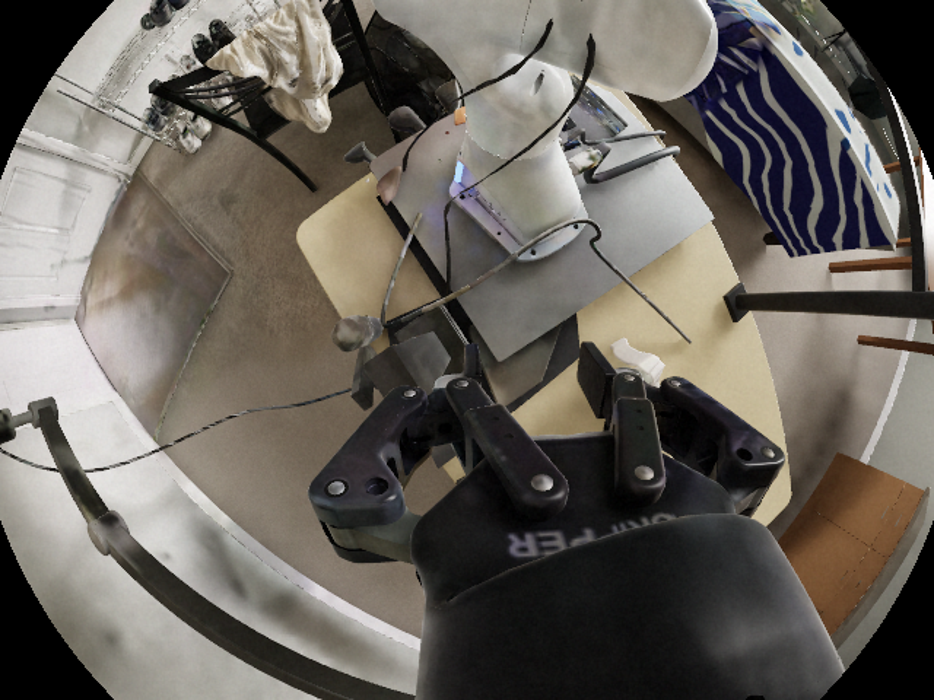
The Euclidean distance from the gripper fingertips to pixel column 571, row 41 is 7.7 inches.
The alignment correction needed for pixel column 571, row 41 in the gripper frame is 1.2 inches right and 7.3 inches up.
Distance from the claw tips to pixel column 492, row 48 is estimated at 8.4 inches.
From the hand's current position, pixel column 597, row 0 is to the right.
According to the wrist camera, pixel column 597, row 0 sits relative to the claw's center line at 8.1 inches up.
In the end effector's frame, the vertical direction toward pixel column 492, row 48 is up.
